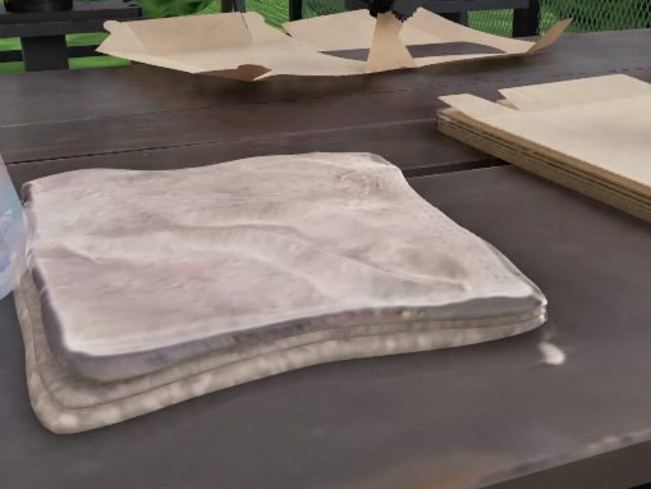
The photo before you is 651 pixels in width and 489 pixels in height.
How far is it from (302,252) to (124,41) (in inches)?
20.37

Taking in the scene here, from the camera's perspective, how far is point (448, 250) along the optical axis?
0.338 metres

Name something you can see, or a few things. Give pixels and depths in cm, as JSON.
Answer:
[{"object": "brown cardboard sheet", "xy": [193, 36], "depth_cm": 81.8}, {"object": "folded beige towel", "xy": [187, 310], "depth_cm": 29.0}]

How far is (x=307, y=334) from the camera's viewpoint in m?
0.288

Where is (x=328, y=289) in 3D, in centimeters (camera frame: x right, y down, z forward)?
(0.1, 1.6, 30.7)

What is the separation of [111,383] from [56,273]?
0.231ft

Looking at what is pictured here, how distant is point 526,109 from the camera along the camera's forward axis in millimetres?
540

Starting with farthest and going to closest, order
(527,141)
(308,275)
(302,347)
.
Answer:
(527,141) → (308,275) → (302,347)

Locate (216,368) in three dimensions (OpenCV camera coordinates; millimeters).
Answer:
(-34, 39, 276)

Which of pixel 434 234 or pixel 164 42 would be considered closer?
pixel 434 234

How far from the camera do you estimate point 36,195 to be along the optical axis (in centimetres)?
38.9

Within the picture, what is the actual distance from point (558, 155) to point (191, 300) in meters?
0.241

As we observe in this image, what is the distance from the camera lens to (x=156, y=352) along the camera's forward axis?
262mm

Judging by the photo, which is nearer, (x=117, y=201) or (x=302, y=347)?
(x=302, y=347)

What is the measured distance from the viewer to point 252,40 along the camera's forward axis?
840 millimetres

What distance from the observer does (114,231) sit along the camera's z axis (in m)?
0.354

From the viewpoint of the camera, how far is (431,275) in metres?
0.318

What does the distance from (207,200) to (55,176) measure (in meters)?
0.081
